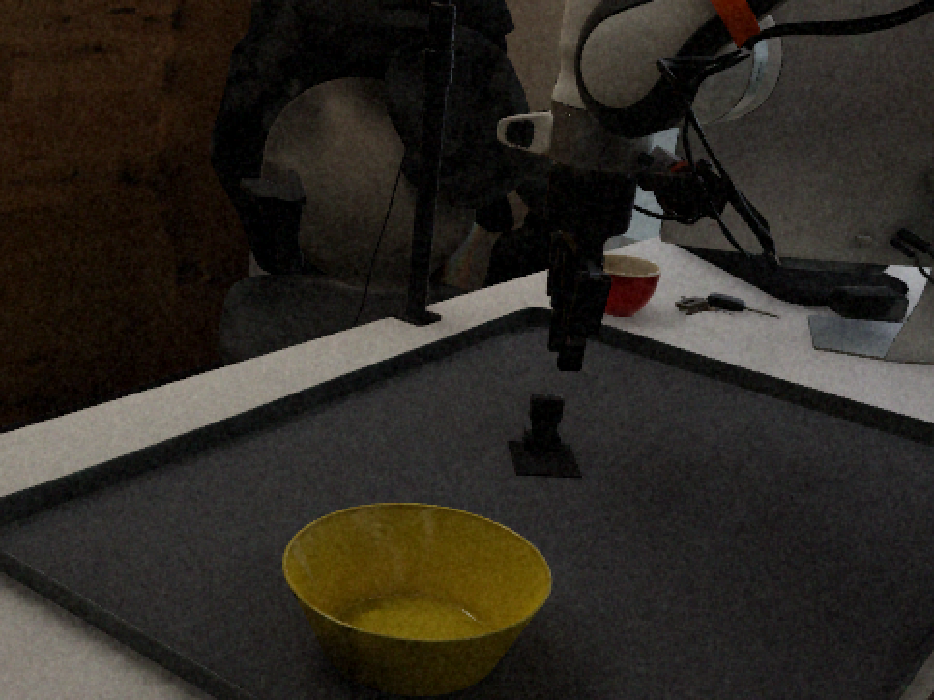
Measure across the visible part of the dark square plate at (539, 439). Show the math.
Actual size ≈ 5.0 cm
Opposite edges: (508, 447), (560, 435)
Size in pixels = sqrt((560 - 508)^2 + (447 - 435)^2) = 53 px
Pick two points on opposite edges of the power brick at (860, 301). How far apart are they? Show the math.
Actual size ≈ 10.5 cm
Opposite edges: (828, 300), (908, 304)
Size in pixels = sqrt((908 - 828)^2 + (304 - 300)^2) = 80 px
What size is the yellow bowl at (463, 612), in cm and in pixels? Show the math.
Actual size ≈ 16.3 cm
Opposite edges: (298, 599), (546, 599)
Size in pixels = 546 - 298 = 248 px
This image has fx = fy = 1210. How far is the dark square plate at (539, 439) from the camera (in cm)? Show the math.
Depth = focal length * actual size / size in pixels = 1210 * 5.0 / 53 = 114.2 cm
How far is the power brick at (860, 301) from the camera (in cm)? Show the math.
Depth = focal length * actual size / size in pixels = 1210 * 10.5 / 80 = 158.8 cm
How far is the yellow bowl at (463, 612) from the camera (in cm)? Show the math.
Depth = focal length * actual size / size in pixels = 1210 * 16.3 / 248 = 79.5 cm
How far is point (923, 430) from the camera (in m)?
1.239
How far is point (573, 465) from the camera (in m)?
1.113
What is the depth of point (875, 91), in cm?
141.6
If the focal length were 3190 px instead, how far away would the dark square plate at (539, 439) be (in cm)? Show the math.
Depth = focal length * actual size / size in pixels = 3190 * 5.0 / 53 = 300.9 cm
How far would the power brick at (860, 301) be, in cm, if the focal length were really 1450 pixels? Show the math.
Depth = focal length * actual size / size in pixels = 1450 * 10.5 / 80 = 190.3 cm
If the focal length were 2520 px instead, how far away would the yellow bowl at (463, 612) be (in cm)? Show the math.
Depth = focal length * actual size / size in pixels = 2520 * 16.3 / 248 = 165.6 cm
